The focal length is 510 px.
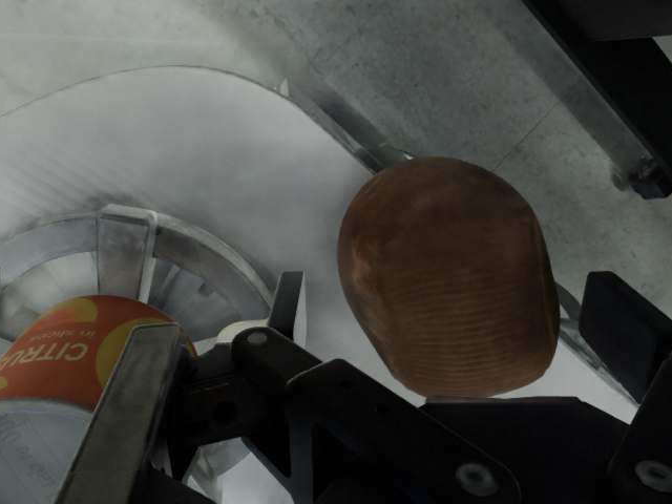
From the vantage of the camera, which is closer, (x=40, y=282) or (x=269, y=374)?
(x=269, y=374)

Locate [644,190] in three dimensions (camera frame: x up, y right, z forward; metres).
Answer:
(0.080, 0.400, 0.652)

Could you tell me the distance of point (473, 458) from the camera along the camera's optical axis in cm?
7.3

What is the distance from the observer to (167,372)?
0.096 metres

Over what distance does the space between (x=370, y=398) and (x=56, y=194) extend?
0.509 feet

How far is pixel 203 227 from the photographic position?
197 millimetres

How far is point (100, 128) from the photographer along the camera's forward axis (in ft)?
0.593

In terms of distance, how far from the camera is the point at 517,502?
67 millimetres

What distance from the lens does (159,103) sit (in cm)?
18.0

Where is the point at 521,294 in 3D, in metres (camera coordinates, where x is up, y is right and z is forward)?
(-0.012, 0.052, 0.142)

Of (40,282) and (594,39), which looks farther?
(594,39)

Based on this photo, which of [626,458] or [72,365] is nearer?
[626,458]

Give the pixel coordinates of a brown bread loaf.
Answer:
(446,258)

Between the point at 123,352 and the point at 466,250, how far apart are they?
8.9cm

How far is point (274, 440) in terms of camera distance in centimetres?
11.6

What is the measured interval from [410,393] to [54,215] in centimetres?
16.5

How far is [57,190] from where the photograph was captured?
0.187 metres

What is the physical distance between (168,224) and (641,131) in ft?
1.896
